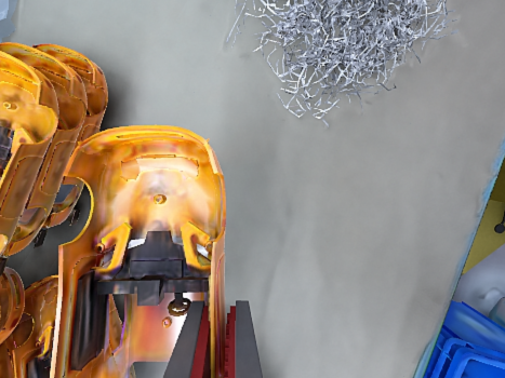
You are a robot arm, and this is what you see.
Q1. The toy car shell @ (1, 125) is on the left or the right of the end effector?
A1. Left

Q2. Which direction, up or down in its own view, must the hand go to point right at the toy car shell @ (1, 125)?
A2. Up

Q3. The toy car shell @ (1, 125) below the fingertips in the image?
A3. Nope

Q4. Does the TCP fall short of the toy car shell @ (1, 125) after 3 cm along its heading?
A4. Yep

